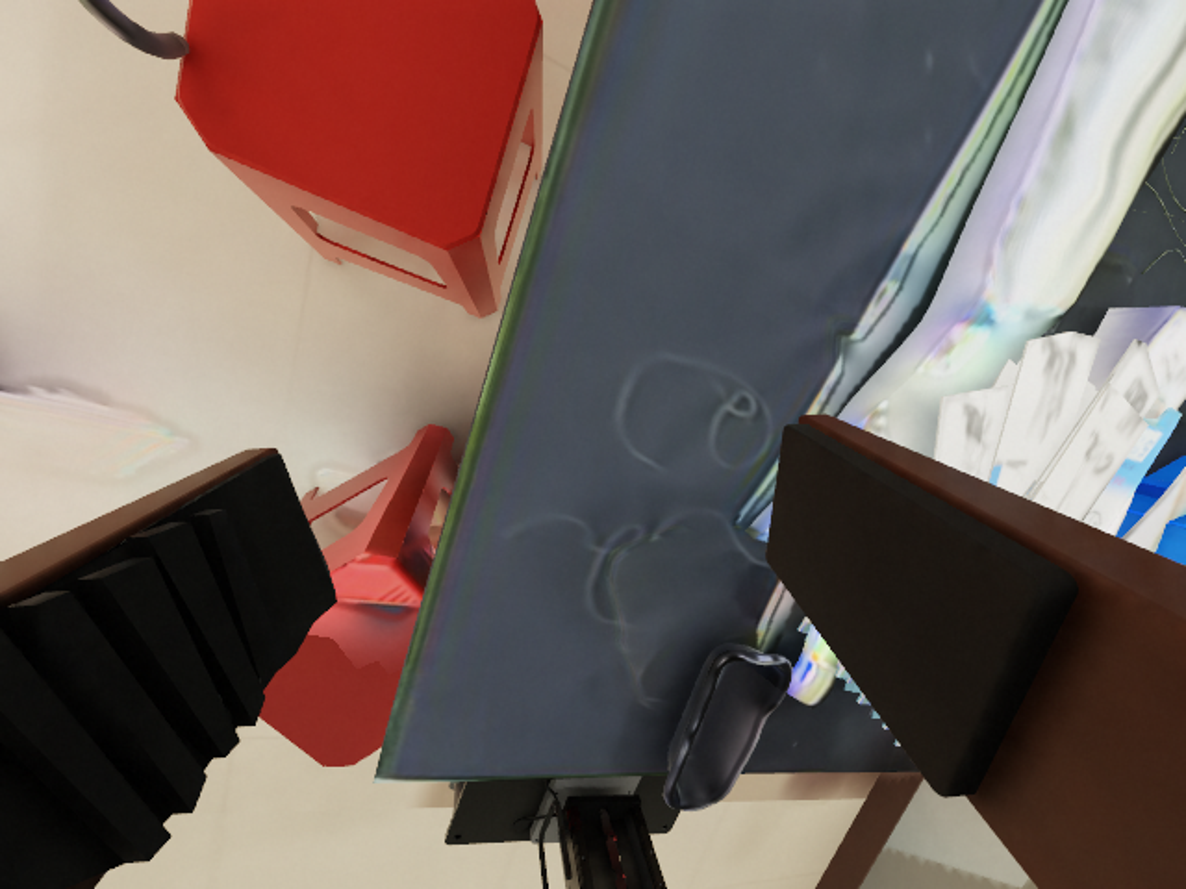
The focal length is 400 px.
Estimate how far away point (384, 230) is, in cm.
41.2
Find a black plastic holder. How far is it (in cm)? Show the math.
Location: (706, 751)
Opposite edges: (684, 710), (755, 746)
Apparent size = √((755 − 684)² + (746 − 710)²) = 80 px
Real size ≈ 4.8 cm
Depth = focal length × real size ÷ apparent size = 400 × 4.8 ÷ 80 = 24.0 cm
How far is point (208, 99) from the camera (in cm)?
33.3
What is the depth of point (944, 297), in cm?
20.8
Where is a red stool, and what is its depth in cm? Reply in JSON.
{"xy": [347, 136], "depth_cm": 36.2}
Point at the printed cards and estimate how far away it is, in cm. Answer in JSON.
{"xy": [1034, 423], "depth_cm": 20.7}
